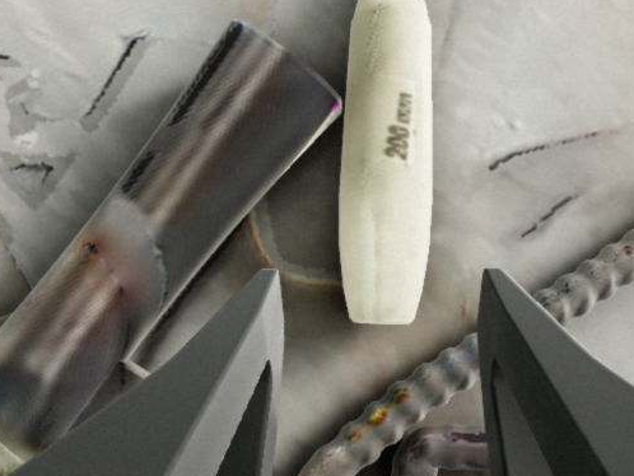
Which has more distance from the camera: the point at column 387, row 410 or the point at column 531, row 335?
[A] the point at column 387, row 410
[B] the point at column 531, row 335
A
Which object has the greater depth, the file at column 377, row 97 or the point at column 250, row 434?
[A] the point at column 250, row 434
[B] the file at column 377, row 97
B
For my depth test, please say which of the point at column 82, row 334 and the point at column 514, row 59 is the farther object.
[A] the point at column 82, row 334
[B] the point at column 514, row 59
B
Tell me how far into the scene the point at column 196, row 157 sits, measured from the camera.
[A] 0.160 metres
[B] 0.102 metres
A
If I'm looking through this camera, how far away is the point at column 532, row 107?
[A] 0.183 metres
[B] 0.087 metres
A
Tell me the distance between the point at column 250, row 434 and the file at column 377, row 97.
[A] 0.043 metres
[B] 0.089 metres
B
